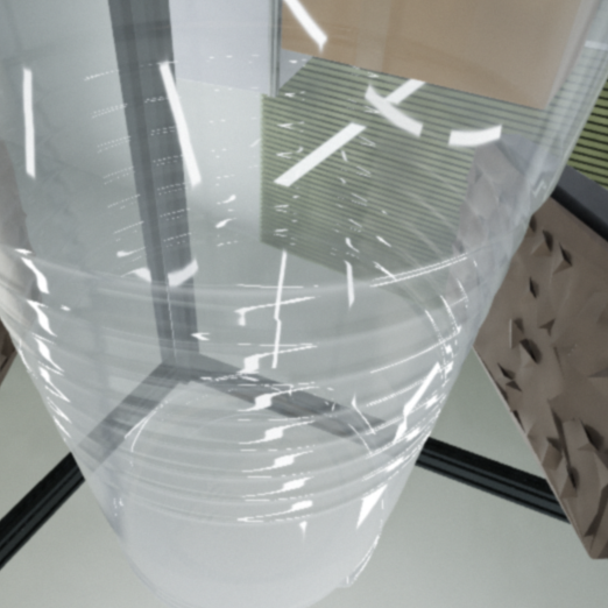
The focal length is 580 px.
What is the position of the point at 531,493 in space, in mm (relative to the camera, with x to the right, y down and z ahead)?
(537, 447, 1385)

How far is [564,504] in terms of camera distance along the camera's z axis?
0.06 meters

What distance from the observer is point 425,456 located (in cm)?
144.4

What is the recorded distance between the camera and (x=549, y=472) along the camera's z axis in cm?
6.0

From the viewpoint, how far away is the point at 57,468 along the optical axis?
1.32m

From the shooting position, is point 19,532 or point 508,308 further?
point 19,532

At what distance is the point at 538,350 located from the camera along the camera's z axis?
62mm

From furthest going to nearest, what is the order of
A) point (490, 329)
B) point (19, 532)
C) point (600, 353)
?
point (19, 532) → point (490, 329) → point (600, 353)

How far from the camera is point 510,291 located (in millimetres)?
67

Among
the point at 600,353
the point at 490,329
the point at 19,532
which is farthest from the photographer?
the point at 19,532

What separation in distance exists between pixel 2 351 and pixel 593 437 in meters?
0.06

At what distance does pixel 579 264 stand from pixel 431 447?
145.1 centimetres

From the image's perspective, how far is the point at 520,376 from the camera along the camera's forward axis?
65 mm

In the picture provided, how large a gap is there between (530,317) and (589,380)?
0.043 feet

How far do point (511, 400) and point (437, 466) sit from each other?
57.92 inches

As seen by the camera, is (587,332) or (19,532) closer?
(587,332)

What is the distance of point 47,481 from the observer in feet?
4.26

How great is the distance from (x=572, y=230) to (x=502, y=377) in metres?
0.02

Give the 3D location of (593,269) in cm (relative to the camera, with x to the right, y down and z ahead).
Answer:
(2.5, -0.3, 5.1)

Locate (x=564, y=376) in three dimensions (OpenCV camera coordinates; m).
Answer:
(0.025, 0.007, 0.057)

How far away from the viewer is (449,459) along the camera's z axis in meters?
1.42
